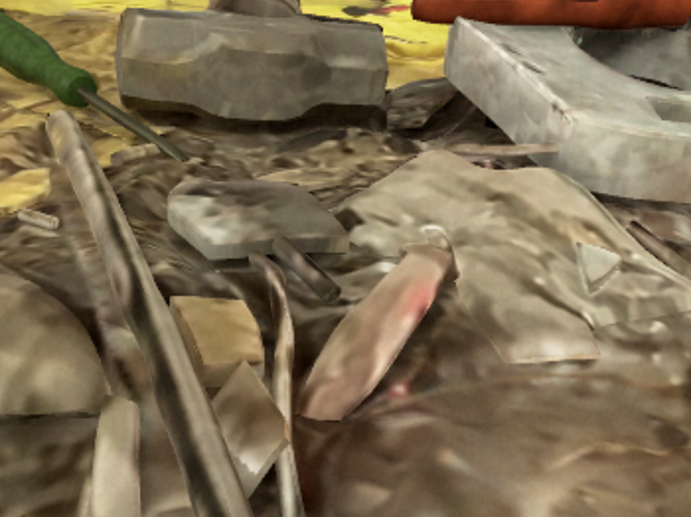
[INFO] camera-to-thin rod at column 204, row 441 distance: 204 mm
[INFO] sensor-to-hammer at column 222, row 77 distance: 398 mm
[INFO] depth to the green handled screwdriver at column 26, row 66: 411 mm
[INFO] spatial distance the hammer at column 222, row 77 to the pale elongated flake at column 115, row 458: 209 mm
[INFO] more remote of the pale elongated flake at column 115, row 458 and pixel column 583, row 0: pixel column 583, row 0
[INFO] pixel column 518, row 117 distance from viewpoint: 354 mm
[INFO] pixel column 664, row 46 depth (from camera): 425 mm
